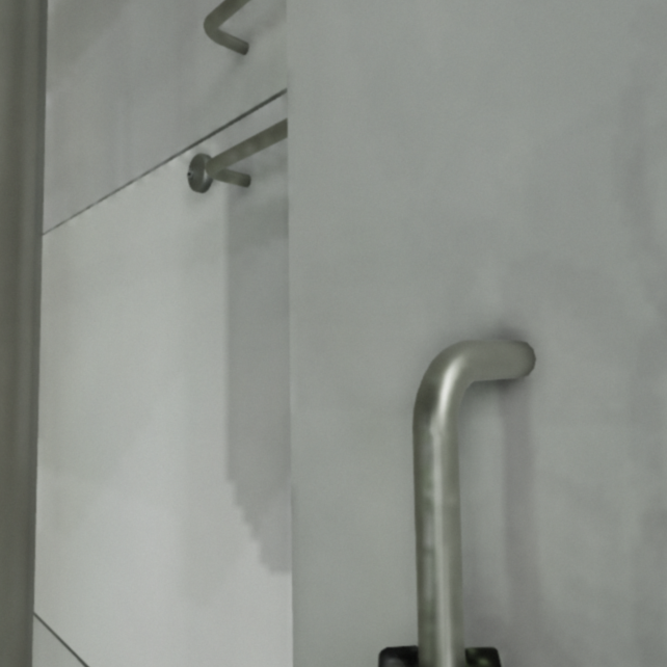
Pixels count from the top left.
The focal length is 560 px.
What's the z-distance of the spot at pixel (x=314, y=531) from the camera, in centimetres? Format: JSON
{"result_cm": 15.6}
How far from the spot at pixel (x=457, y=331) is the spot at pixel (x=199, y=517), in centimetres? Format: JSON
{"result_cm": 29.3}
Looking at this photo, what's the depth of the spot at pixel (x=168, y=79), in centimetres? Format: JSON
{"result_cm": 41.9}
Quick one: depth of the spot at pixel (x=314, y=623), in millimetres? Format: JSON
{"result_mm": 155}
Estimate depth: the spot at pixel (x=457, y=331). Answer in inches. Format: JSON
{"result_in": 4.7}
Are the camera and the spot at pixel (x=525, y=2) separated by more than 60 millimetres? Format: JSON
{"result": true}
